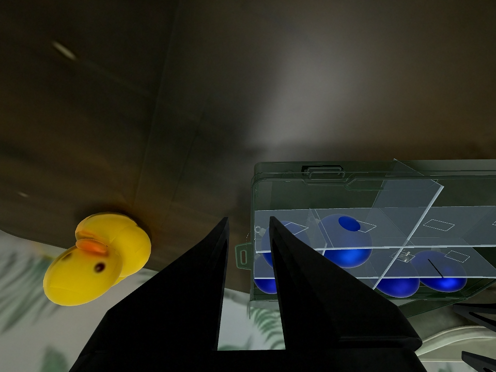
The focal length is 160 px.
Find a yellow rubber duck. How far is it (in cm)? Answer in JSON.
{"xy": [89, 262], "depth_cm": 15.4}
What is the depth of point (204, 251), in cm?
6.7
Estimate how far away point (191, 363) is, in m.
0.032
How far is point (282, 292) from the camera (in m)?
0.086
